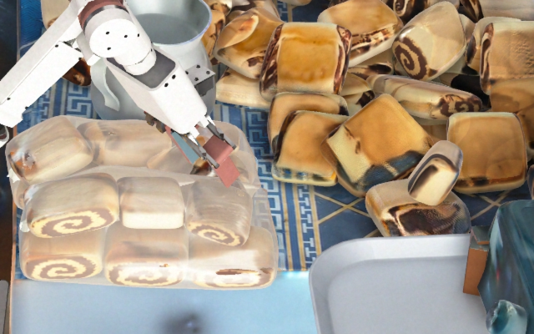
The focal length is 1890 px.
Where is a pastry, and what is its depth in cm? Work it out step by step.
Location: (496, 149)
Opposite edges: (483, 112), (490, 192)
Size in the image = √((490 - 483)² + (192 - 112)²) = 80 px
True size ≈ 10.9 cm
Distance = focal length · true size / size in the image = 1890 · 10.9 / 80 = 257.5 cm
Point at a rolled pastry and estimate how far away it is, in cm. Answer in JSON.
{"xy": [438, 174], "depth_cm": 234.4}
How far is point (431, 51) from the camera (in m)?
2.606
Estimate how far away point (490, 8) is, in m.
2.733
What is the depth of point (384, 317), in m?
2.139
